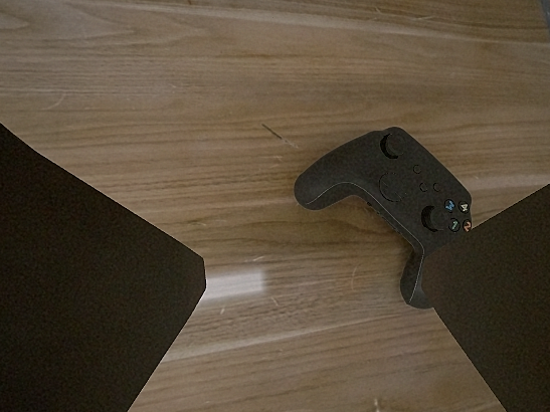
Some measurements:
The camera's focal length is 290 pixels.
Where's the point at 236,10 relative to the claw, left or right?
Left
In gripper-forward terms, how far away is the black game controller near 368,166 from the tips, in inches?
Approx. 5.2in
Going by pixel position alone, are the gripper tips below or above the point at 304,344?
Above
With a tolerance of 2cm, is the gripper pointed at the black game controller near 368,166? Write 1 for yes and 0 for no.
0
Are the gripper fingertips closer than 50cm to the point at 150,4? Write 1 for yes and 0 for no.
1
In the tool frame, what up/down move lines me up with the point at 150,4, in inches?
Up 5.5in
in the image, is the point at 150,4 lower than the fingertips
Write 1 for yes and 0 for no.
0
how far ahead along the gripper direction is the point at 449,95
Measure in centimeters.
Approx. 24.0cm
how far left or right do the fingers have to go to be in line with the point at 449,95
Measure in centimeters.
Right 15.1cm
